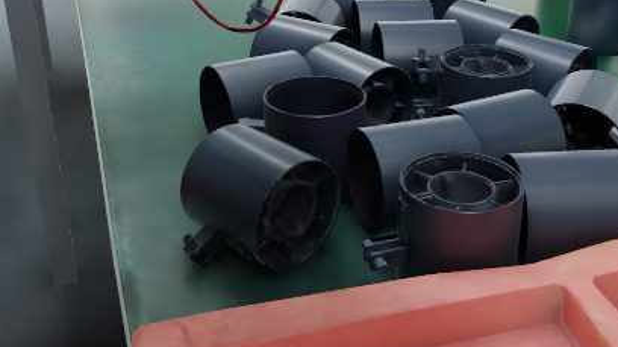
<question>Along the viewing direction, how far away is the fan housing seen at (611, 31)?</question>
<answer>0.634 meters</answer>
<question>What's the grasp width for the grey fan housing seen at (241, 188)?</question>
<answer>0.074 meters</answer>
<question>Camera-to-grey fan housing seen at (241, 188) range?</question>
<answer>0.357 meters</answer>
